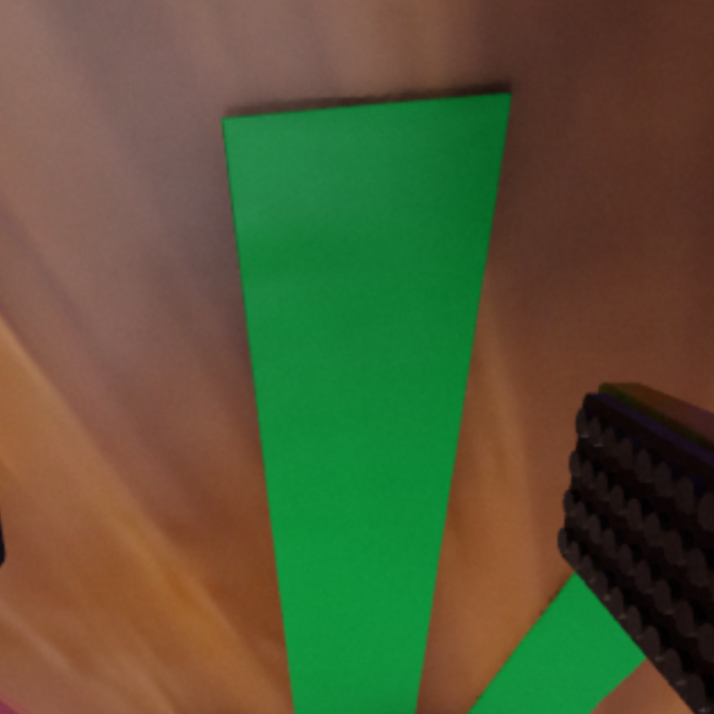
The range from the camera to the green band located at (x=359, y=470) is 207 mm.
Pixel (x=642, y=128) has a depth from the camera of 162 mm.
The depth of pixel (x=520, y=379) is 196 mm.
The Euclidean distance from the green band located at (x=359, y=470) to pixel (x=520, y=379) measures 46 mm.
